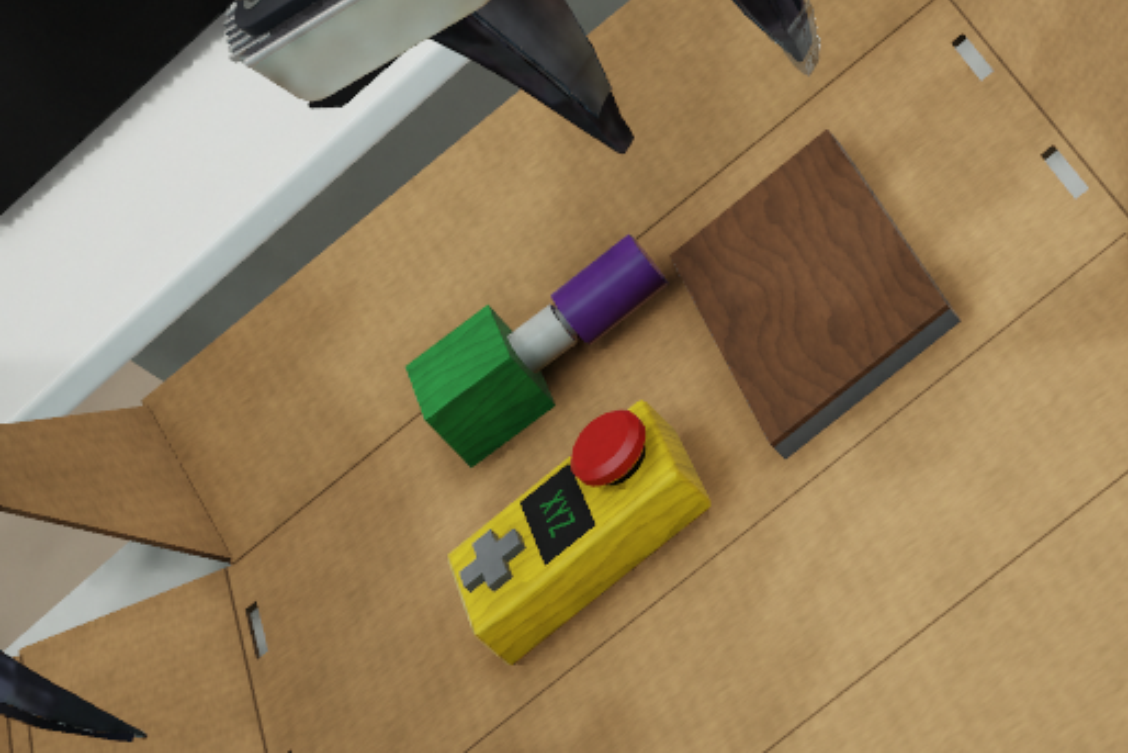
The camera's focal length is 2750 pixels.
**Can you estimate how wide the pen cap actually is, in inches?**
0.7

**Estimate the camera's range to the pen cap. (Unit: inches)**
31.8

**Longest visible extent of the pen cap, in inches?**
1.2

